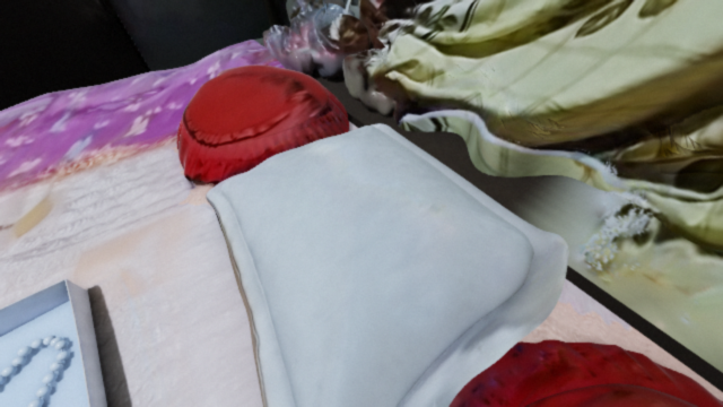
Which of the spot at column 199, row 187 and the pale grey pillow at column 390, row 228 is at the greater distance from the camera?
a. the pale grey pillow at column 390, row 228
b. the spot at column 199, row 187
b
How far is the white bead bracelet at column 55, row 366 from where the picture was taken?
a. 21 in
b. 10 in
b
How much larger is the depth of the spot at column 481, row 218 than that of the spot at column 427, row 329? A rough figure will do.
2 in
Need to know if the spot at column 70, row 343 is further from the camera than the spot at column 330, row 119.
a. Yes
b. No
b
Quick one: depth of the spot at column 28, row 86?
a. 197 in
b. 19 in
c. 90 in
d. 41 in
d
Could you estimate how far the spot at column 319, row 305 is from the camera?
a. 9 in
b. 4 in
c. 6 in
a
In three-dimensional space, how far apart are the spot at column 28, row 86 and the pale grey pillow at column 390, row 228?
a. 67 in
b. 17 in
c. 33 in
d. 8 in
a
